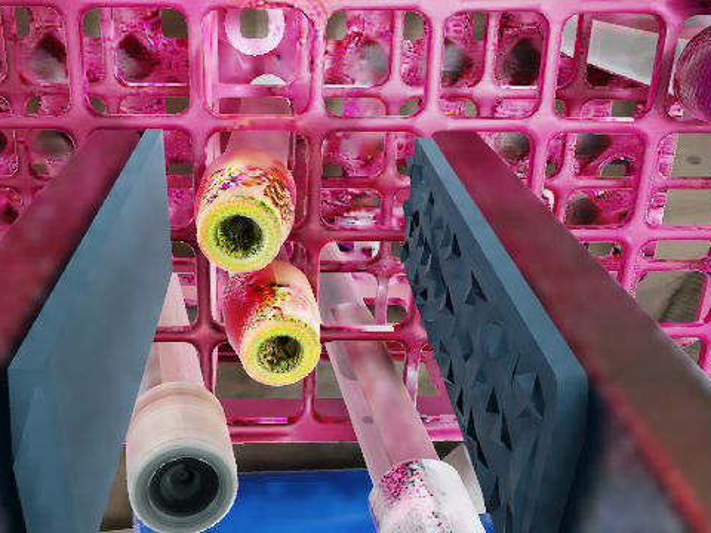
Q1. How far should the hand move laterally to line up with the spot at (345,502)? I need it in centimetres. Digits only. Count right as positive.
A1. 1.9

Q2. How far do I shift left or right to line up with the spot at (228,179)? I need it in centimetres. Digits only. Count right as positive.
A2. -0.8

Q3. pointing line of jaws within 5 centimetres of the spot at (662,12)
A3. No.

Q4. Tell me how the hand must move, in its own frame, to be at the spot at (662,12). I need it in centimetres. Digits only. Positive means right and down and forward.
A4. [6.3, -1.9, 3.7]

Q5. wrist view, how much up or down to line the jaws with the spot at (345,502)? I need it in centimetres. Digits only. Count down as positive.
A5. 12.0

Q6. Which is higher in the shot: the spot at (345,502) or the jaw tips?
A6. The jaw tips.

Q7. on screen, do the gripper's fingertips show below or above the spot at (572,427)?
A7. Above.

